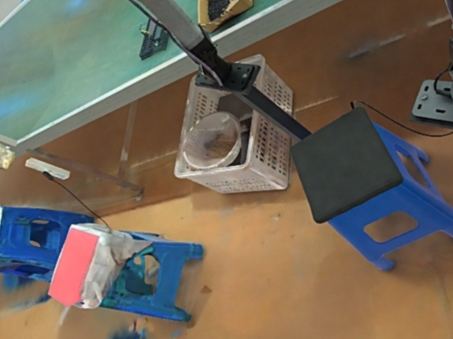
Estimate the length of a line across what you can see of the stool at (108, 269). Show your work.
Real span ~ 51.4 cm
Edges: (57, 261), (179, 281)
Span in pixels = sqrt((179 - 57)**2 + (281 - 261)**2) = 124 px
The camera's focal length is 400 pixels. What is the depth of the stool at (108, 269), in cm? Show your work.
Depth = focal length * real span / span in pixels = 400 * 51.4 / 124 = 165.8 cm
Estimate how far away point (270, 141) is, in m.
1.672
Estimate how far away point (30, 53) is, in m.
2.299
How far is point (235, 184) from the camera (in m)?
1.758
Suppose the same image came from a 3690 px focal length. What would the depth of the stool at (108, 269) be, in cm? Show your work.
Depth = focal length * real span / span in pixels = 3690 * 51.4 / 124 = 1529.6 cm
